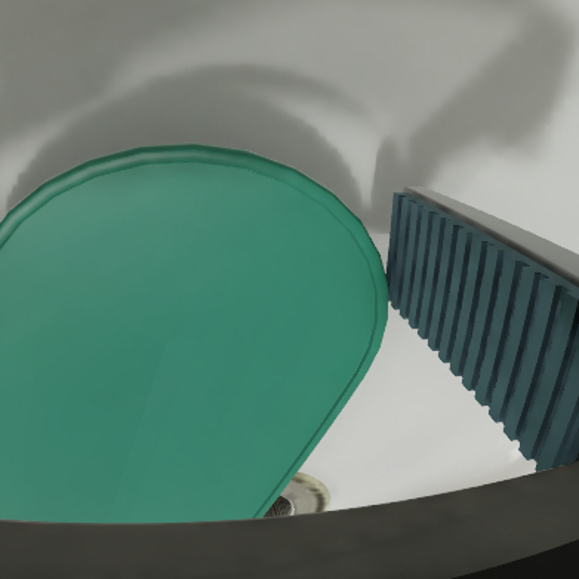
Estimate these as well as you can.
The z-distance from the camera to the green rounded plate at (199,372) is 11 cm.
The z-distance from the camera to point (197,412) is 12 cm.
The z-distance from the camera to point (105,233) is 9 cm.
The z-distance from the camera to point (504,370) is 7 cm.
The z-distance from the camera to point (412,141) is 11 cm.
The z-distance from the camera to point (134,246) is 9 cm.
